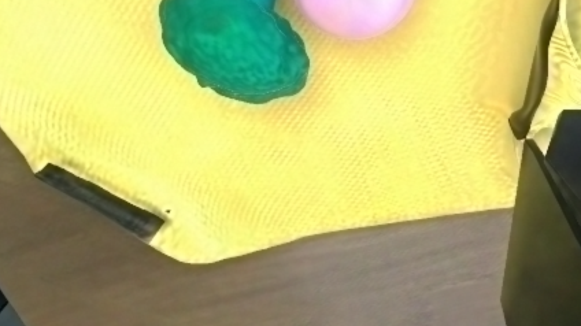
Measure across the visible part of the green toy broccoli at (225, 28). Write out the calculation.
True size ≈ 4.1 cm
Opposite edges: (163, 39), (284, 18)
Apparent size = √((284 − 163)² + (39 − 18)²) = 123 px
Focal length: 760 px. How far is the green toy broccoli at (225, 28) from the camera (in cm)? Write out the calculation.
Distance from the camera = focal length × true size ÷ apparent size = 760 × 4.1 ÷ 123 = 25.3 cm
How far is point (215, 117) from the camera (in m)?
0.303
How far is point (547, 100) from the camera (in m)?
0.251
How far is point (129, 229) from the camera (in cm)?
31.7
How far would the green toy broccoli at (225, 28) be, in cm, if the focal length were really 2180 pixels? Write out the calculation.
Distance from the camera = focal length × true size ÷ apparent size = 2180 × 4.1 ÷ 123 = 72.7 cm
